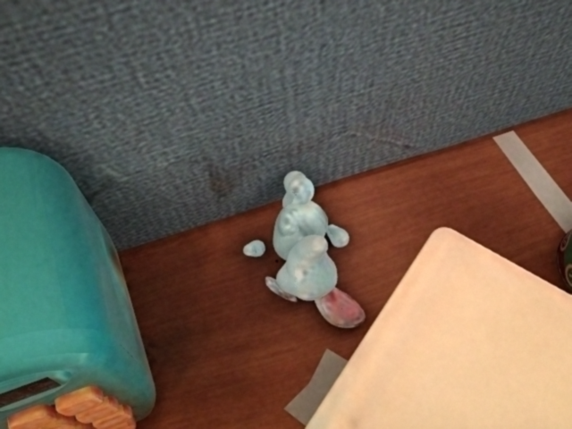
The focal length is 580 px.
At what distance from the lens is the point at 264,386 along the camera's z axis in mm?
339

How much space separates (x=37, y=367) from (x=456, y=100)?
0.285 meters

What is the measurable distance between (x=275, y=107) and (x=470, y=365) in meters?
0.166

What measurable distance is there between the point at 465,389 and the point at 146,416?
19.0 centimetres

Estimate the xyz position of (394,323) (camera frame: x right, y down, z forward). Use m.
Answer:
(0.047, 0.047, 0.249)

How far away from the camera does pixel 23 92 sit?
253 millimetres

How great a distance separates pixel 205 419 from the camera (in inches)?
13.08

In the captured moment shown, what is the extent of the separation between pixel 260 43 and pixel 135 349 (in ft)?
0.528

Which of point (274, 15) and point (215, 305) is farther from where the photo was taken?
point (215, 305)

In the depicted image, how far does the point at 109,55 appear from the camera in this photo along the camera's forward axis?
25.1 centimetres

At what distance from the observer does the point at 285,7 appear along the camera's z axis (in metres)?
0.259

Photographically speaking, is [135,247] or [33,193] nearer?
[33,193]

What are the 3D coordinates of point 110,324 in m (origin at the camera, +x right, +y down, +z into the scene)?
(-0.075, 0.047, 0.246)

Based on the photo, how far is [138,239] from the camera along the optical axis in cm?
38.9

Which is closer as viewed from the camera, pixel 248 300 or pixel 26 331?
pixel 26 331

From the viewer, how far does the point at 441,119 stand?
0.382 metres

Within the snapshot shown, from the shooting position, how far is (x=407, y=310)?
0.251m

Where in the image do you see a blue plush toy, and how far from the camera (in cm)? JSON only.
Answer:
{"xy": [304, 263], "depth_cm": 33.3}
